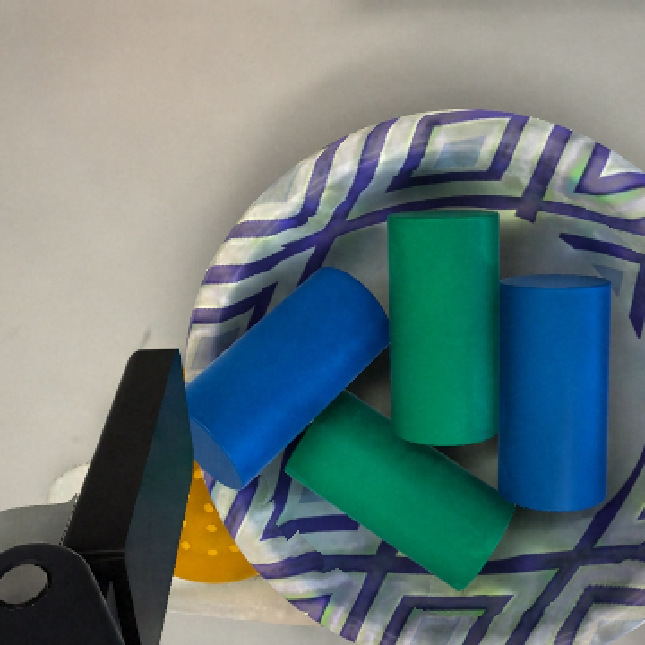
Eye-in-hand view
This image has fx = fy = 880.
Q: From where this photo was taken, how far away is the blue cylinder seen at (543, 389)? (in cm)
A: about 22.4 centimeters
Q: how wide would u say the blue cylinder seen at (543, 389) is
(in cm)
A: about 2.8 centimeters
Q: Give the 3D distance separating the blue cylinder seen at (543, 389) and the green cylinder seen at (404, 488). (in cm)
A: about 4.5 centimeters
